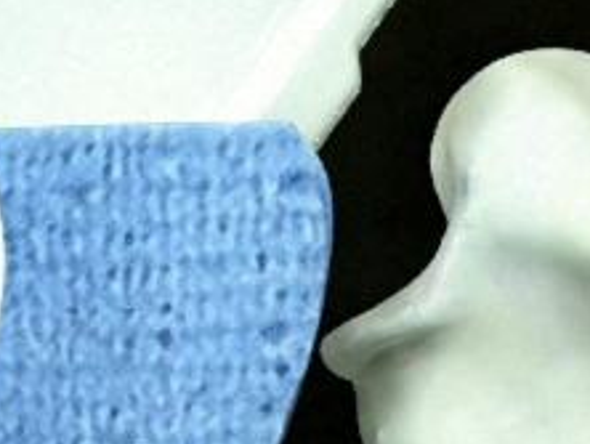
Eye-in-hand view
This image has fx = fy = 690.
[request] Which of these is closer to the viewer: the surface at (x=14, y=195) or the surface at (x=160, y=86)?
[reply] the surface at (x=14, y=195)
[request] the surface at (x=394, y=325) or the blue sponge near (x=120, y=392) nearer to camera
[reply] the blue sponge near (x=120, y=392)
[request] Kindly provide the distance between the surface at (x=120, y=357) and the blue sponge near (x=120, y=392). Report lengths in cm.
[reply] 0.6 cm
